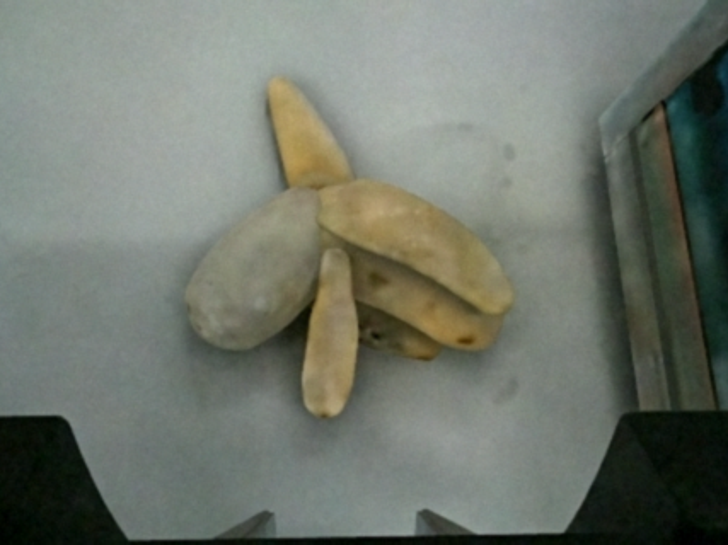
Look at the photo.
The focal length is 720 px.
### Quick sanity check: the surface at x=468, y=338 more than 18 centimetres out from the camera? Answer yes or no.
Yes.

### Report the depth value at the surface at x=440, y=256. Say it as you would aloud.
Twenty-four centimetres.

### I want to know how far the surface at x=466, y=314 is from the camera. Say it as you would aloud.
Twenty-five centimetres.

